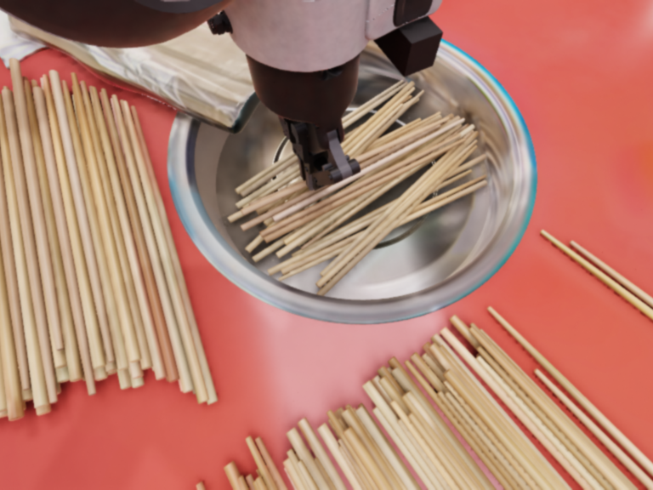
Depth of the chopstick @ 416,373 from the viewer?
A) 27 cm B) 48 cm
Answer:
A
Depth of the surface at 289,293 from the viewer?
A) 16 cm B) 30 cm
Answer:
B
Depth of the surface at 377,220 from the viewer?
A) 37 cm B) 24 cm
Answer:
A
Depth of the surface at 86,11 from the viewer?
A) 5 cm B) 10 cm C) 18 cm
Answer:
B
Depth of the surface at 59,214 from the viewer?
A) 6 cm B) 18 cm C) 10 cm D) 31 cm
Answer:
D
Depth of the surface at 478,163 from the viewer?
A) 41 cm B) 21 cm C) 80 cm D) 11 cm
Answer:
A
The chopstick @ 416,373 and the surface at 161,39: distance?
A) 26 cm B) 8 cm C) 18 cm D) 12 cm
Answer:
A
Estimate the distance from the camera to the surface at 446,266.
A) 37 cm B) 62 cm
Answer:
A
